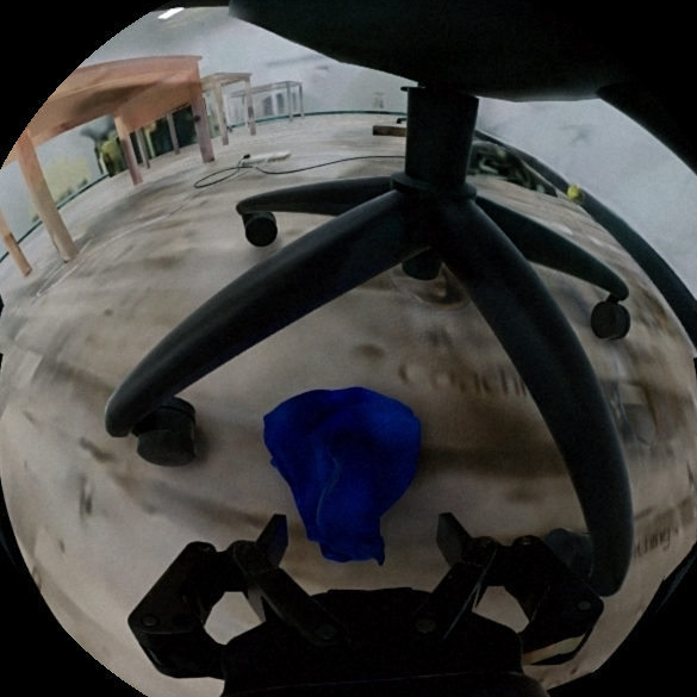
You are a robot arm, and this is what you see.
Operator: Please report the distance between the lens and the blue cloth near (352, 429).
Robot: About 20.0 centimetres from the camera.
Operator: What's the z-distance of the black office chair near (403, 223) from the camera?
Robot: 18.7 centimetres.
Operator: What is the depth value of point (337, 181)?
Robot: Estimated at 26.3 centimetres.
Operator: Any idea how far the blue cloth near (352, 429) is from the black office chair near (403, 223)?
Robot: I get 15.9 centimetres.
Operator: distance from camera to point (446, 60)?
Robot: About 8.3 centimetres.
